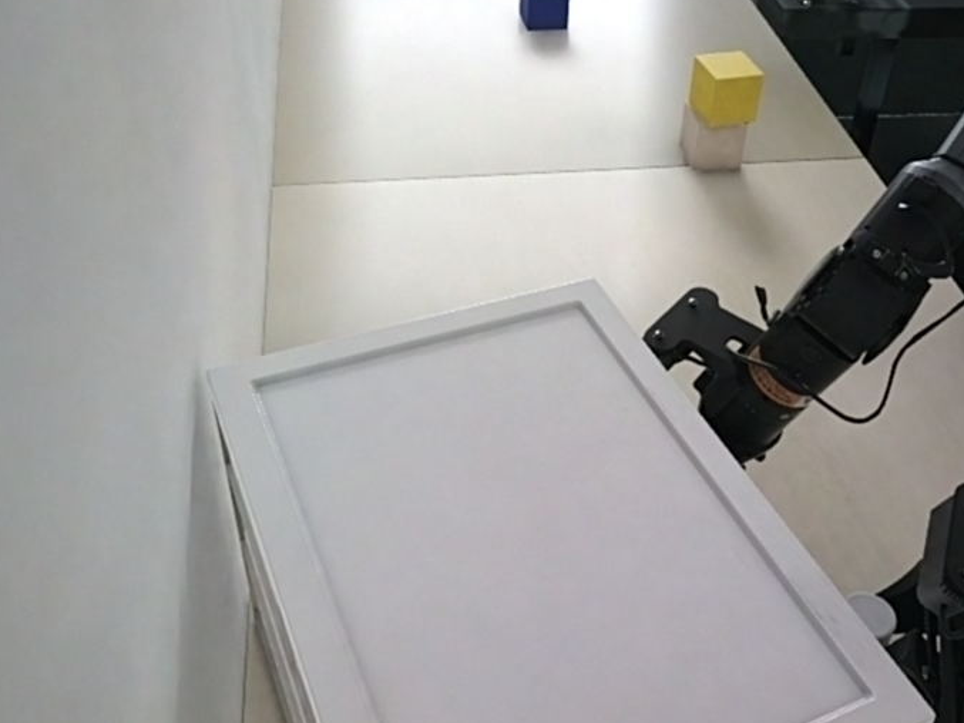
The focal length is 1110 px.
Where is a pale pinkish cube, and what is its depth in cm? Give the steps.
Pixel: (729, 152)
Edge pixels: (680, 134), (744, 145)
Size in pixels = sqrt((744 - 680)^2 + (145 - 134)^2) = 65 px
Physical size ≈ 7.9 cm
Distance from the camera = focal length * physical size / size in pixels = 1110 * 7.9 / 65 = 134.9 cm
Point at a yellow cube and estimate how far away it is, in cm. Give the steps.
Pixel: (739, 78)
Edge pixels: (721, 125), (731, 52)
Size in pixels = sqrt((731 - 721)^2 + (125 - 52)^2) = 74 px
Physical size ≈ 8.6 cm
Distance from the camera = focal length * physical size / size in pixels = 1110 * 8.6 / 74 = 129.0 cm
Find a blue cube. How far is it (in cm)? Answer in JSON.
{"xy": [550, 3], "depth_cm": 153.7}
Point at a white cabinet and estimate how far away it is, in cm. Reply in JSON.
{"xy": [541, 550], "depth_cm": 55.1}
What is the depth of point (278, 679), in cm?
72.9
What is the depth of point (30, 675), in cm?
30.9
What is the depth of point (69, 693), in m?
0.34
